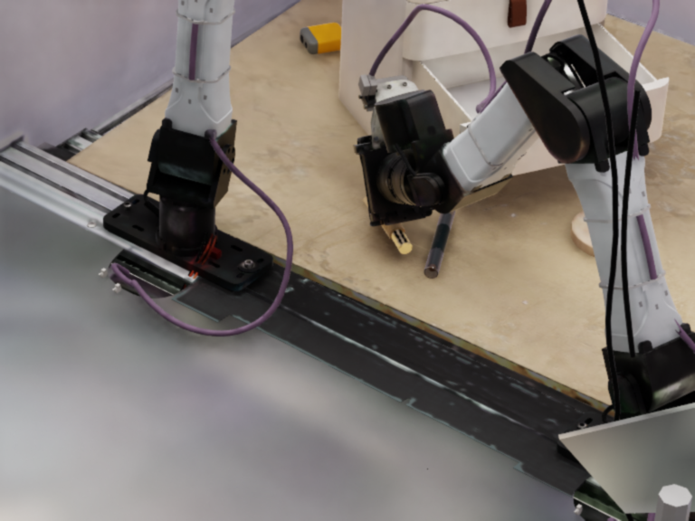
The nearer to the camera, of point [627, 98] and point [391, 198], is point [627, 98].
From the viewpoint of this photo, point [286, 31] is 309 cm away.
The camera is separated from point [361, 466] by 241 cm.
